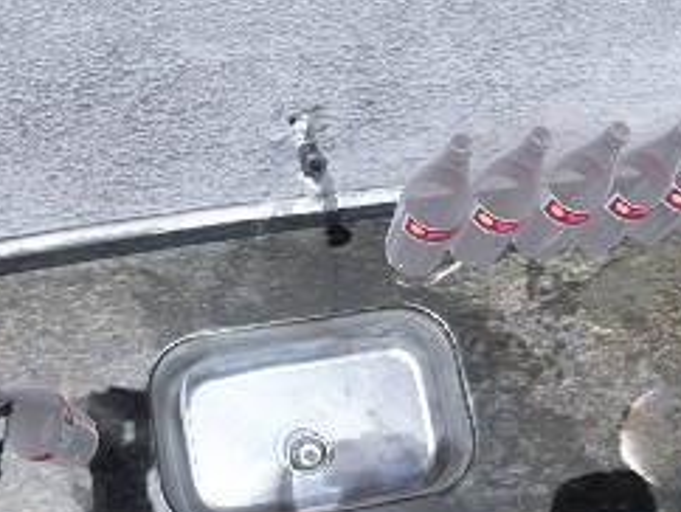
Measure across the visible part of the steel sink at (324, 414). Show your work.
Physical size ≈ 43.6 cm
Opposite edges: (152, 443), (469, 391)
Apparent size = √((469 - 152)² + (443 - 391)²) = 321 px
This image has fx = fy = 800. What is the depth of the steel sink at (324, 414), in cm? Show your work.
Distance from the camera = focal length × physical size / apparent size = 800 × 43.6 / 321 = 108.7 cm
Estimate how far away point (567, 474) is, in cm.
106.9
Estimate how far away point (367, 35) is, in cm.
71.4
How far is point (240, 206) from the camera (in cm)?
103.1
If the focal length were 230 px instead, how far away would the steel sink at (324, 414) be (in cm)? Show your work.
Distance from the camera = focal length × physical size / apparent size = 230 × 43.6 / 321 = 31.2 cm
